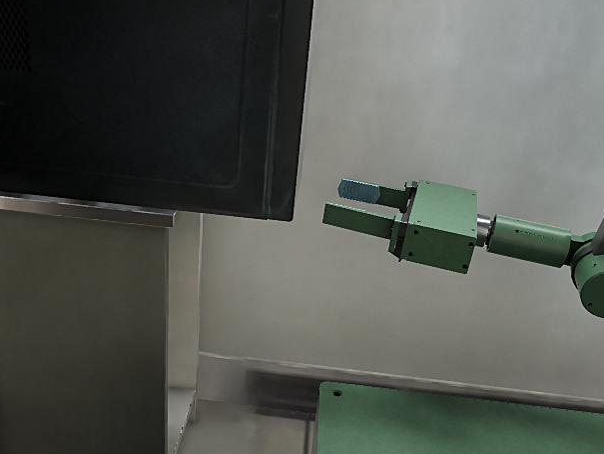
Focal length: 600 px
[INFO] the surface at (495,244) depth (from camera): 67.3 cm
[INFO] camera-to-surface at (154,44) distance: 56.1 cm
[INFO] line length the surface at (154,44) to the surface at (244,66): 8.6 cm
[INFO] the surface at (244,66) camera distance: 56.4 cm
[INFO] distance from camera to the surface at (227,190): 60.9 cm
[INFO] the surface at (37,179) depth estimate: 61.6 cm
[INFO] the surface at (37,179) ↔ the surface at (227,190) distance: 20.0 cm
[INFO] camera depth of the surface at (86,224): 64.6 cm
